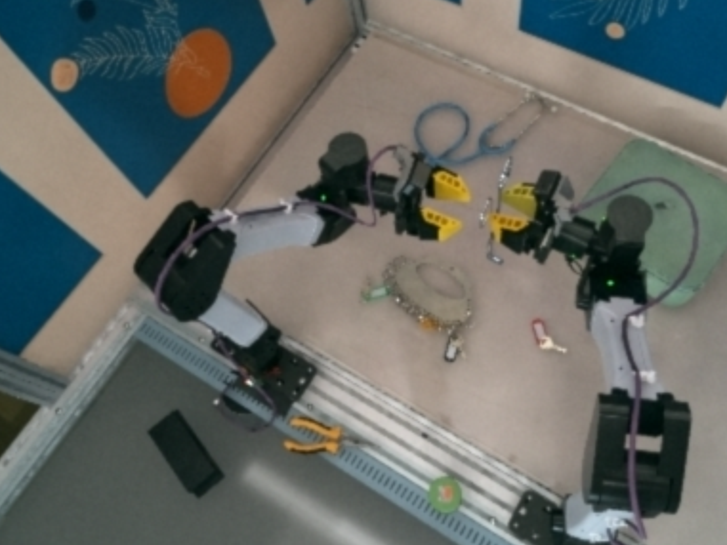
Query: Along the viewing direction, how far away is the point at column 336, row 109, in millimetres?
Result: 1397
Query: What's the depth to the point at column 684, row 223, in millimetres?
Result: 1065
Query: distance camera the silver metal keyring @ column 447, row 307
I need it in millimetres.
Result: 1163
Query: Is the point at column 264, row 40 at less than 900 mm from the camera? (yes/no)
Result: no
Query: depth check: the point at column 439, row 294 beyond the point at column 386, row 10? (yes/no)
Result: no
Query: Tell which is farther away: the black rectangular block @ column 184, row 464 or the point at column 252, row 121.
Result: point at column 252, row 121
